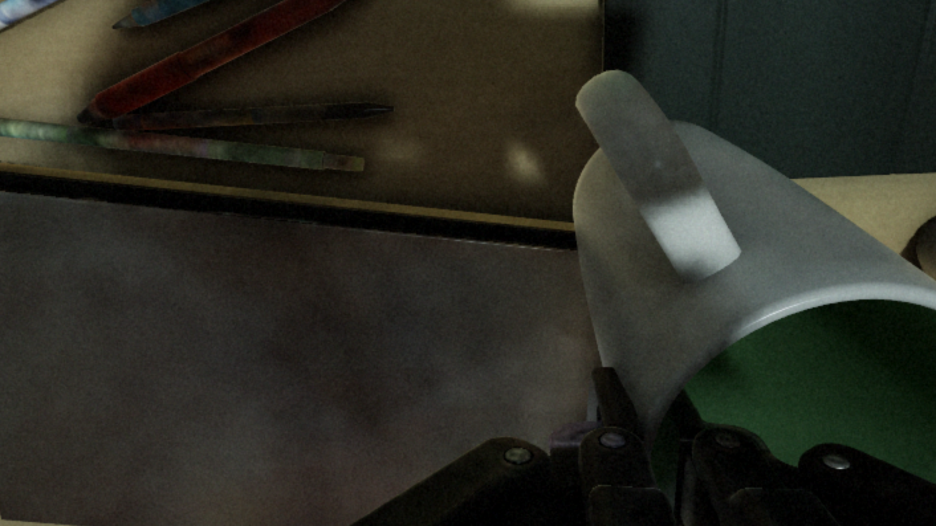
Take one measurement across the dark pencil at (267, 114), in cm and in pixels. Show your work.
Real size ≈ 13.2 cm
Edges: (112, 123), (394, 108)
Size in the image = sqrt((394 - 112)^2 + (123 - 108)^2) = 282 px
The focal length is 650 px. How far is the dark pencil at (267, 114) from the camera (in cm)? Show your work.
Distance = focal length * real size / size in the image = 650 * 13.2 / 282 = 30.4 cm
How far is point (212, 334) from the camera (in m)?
0.334
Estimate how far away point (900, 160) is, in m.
0.302
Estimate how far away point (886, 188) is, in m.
0.322
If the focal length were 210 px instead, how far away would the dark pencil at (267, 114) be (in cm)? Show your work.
Distance = focal length * real size / size in the image = 210 * 13.2 / 282 = 9.8 cm
